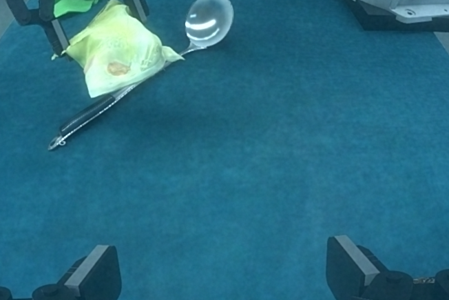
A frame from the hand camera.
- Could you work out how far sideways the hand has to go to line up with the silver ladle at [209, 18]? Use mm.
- 18 mm to the left
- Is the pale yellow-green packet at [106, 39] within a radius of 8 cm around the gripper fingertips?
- no
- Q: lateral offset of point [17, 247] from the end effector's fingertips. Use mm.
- 180 mm to the left
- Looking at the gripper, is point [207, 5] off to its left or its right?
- left
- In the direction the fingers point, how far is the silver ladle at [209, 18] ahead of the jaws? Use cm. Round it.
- 32 cm
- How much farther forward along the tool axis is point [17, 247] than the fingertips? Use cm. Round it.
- 12 cm
